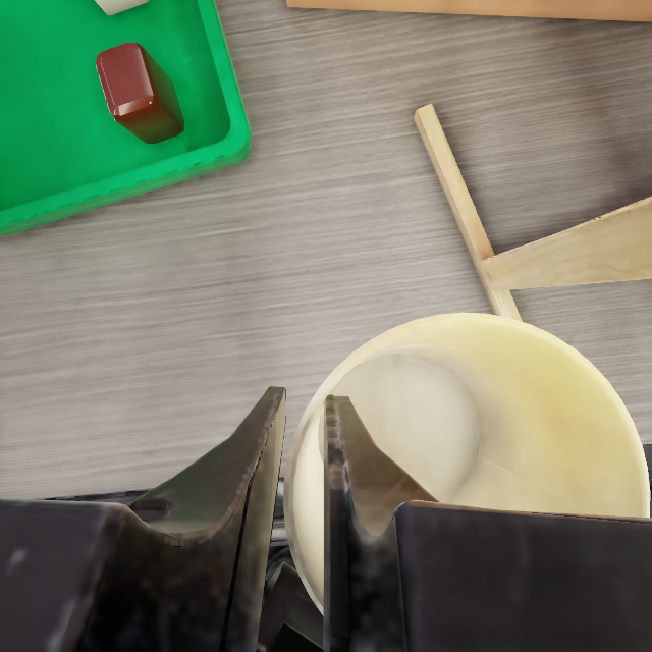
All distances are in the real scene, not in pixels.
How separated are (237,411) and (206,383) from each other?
0.034 meters

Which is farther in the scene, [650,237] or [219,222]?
[219,222]

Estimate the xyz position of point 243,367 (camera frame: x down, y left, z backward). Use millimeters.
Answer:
(34, 67, -484)

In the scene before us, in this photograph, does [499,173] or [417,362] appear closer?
[417,362]

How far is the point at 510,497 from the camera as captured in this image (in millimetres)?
192

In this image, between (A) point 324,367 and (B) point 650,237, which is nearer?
(B) point 650,237

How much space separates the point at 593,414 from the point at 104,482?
44.6 centimetres

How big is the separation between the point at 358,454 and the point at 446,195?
0.389m

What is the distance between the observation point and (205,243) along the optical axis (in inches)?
19.13

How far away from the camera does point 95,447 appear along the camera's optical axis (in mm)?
496

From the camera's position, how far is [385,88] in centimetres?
47.2

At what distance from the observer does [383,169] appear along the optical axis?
47.3cm

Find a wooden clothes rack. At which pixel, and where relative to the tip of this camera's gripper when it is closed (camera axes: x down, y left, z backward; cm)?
[543, 262], offset (-4.6, -11.0, -15.1)

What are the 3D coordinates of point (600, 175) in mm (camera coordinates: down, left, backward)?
(-115, -211, -458)

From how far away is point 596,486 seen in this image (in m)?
0.148

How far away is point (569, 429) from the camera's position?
0.517 ft

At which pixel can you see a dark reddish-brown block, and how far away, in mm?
[151,105], 416 mm

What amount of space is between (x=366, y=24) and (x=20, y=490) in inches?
18.73

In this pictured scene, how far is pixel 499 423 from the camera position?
20.8cm
